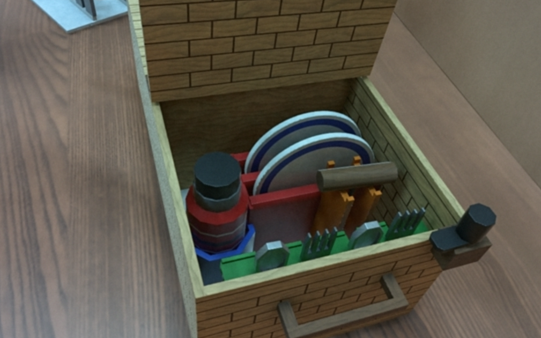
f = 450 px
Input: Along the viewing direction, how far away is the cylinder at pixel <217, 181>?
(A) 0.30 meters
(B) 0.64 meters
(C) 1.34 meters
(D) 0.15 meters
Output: A
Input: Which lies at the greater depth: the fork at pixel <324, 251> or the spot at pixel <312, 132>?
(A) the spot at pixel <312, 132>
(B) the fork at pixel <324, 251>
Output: A
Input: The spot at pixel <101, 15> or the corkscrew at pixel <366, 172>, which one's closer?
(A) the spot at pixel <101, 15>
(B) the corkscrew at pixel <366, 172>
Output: B
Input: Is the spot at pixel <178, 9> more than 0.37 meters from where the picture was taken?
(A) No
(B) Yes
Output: A
